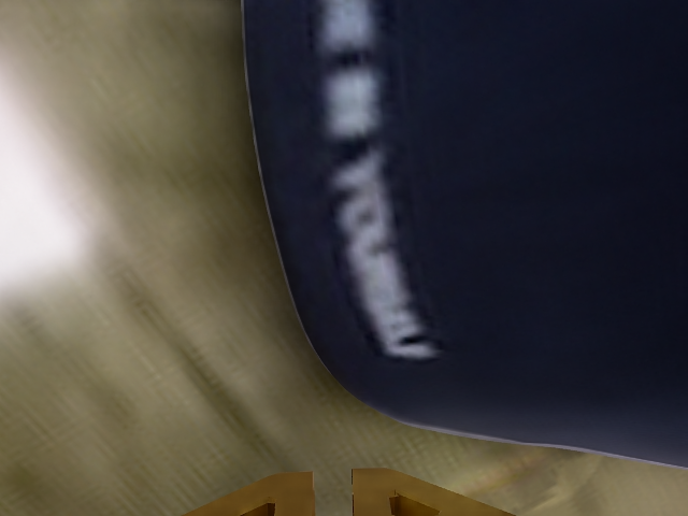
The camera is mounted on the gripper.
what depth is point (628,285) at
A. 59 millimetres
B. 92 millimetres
B. 92 millimetres

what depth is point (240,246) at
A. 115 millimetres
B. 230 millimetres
A. 115 millimetres

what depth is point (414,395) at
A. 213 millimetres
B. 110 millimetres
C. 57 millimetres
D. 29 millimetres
B. 110 millimetres

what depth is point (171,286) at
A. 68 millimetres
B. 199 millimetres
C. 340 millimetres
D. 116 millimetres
D. 116 millimetres

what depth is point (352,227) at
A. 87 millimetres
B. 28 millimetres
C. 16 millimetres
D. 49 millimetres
A. 87 millimetres

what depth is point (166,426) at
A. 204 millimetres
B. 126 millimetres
B. 126 millimetres

